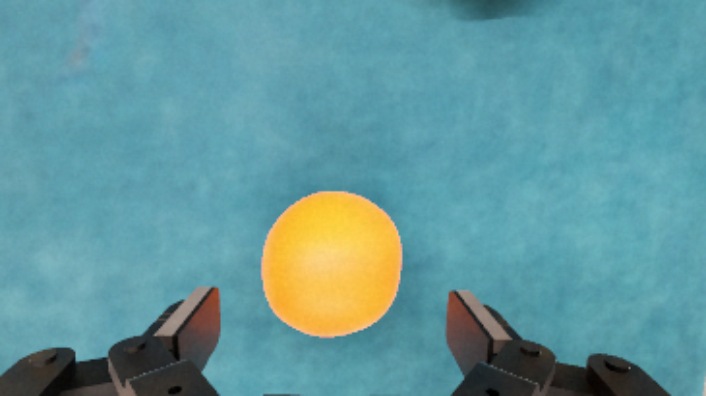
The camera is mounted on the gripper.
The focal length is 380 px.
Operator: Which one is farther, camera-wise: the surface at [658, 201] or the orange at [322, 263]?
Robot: surface at [658, 201]
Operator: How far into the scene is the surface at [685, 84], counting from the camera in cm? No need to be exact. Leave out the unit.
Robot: 24
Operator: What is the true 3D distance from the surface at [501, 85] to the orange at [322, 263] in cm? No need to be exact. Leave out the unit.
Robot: 16
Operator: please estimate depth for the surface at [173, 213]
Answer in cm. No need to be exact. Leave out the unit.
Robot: 24
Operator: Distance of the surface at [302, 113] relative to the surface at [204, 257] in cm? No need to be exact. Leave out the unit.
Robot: 11
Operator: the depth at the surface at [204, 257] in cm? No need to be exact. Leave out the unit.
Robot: 24
